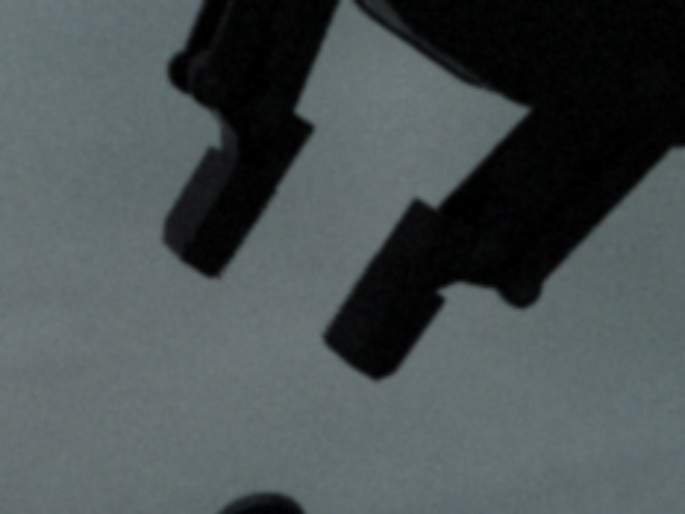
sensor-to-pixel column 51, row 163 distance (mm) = 616
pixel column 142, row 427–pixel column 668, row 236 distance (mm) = 182
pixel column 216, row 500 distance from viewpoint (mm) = 417
